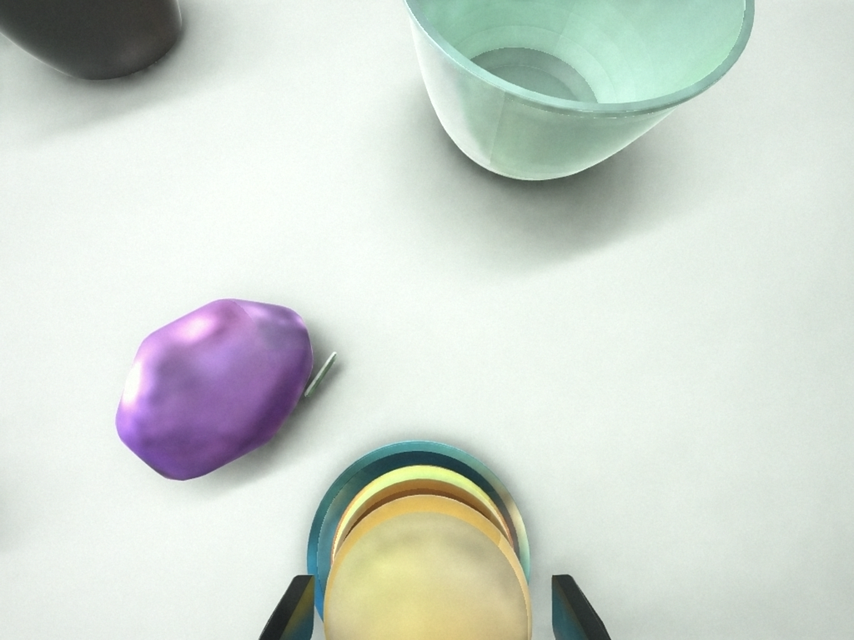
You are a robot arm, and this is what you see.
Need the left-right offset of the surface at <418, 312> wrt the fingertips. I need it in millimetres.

7 to the left

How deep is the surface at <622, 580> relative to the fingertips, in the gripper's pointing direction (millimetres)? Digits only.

29

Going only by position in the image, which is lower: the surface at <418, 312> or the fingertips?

the fingertips

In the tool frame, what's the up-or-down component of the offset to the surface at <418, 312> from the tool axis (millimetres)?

110 up

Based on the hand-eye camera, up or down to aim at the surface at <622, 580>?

down

